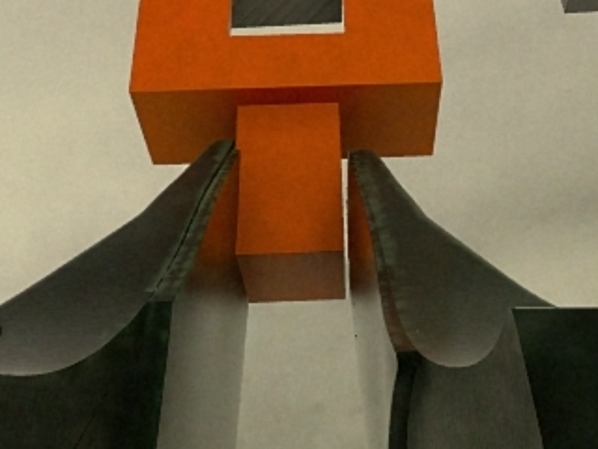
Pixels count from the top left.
What's the camera depth reading for the spot at column 320, row 66?
[A] 94 millimeters
[B] 143 millimeters
[C] 62 millimeters
[D] 41 millimeters

[B]

Do you think the spot at column 522, row 440 or the orange fork-shaped bracket seen at column 251, row 85 is closer to the camera?
[A] the spot at column 522, row 440
[B] the orange fork-shaped bracket seen at column 251, row 85

[A]

Report the depth value at the spot at column 27, row 268.
[A] 296 millimeters
[B] 565 millimeters
[C] 2054 millimeters
[D] 1077 millimeters

[A]

Compared with the spot at column 402, row 0, is the spot at column 139, row 335 farther from the camera?
[A] No
[B] Yes

[A]

From the camera's point of view, is the spot at column 225, row 8 or the spot at column 505, row 53 farther away?
[A] the spot at column 505, row 53
[B] the spot at column 225, row 8

[A]

